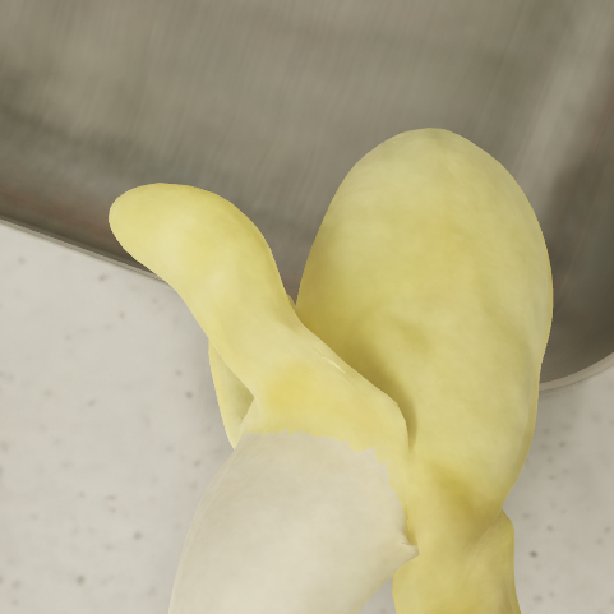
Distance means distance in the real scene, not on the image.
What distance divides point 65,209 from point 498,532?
0.775ft

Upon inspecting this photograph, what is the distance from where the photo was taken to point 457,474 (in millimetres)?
192

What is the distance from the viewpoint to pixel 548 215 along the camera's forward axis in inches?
15.28

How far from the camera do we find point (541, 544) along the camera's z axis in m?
0.252

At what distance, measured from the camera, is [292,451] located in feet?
0.636

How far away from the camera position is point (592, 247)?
14.43 inches

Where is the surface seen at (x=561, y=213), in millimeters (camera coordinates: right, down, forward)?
(88, -32, 386)

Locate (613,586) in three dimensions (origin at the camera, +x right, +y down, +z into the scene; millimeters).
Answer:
(71, 65, 253)

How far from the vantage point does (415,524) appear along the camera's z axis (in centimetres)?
19.1

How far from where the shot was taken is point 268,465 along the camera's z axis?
0.641 ft

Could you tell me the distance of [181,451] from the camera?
0.816 feet

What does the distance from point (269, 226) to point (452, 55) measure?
8.7cm

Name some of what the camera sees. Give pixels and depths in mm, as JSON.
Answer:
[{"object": "banana", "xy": [384, 484], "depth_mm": 189}]

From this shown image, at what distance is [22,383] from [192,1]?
0.625 ft
